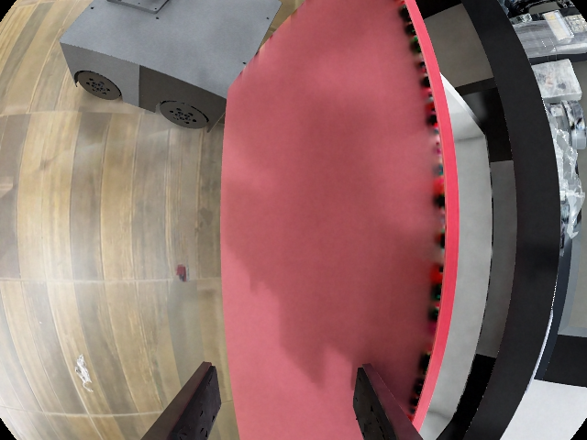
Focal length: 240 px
The lateral and vertical move bringing the gripper in line with pixel <245, 235> is 0.038 metres to the left and 0.063 metres up.
Pixel <481, 213> lies roughly 0.386 metres from the fingertips.
In this image, pixel <446, 359> sits on the gripper's right.
The approach-axis offset between the TCP and pixel <245, 235> is 0.115 metres.
